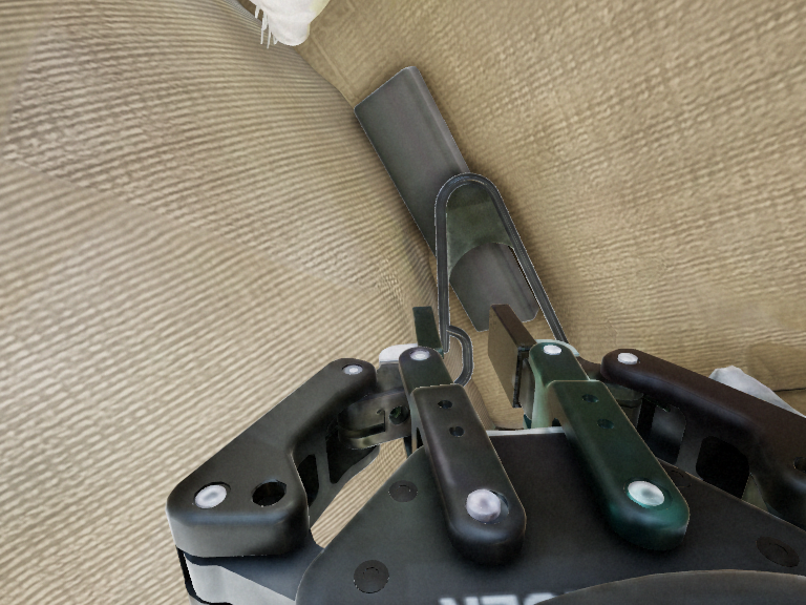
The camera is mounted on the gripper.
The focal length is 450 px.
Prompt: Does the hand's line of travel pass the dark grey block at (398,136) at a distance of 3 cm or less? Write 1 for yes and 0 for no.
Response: 0

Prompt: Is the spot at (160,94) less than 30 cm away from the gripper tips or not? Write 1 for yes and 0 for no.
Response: 1

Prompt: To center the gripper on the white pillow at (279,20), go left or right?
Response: Left

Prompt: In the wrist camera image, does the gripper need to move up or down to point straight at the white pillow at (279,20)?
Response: Up

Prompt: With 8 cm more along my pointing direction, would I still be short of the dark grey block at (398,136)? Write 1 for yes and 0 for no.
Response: 1

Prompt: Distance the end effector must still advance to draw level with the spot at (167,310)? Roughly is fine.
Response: 4 cm

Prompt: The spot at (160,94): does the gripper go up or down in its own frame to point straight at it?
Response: Up

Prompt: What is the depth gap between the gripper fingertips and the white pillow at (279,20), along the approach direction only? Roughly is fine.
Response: 12 cm

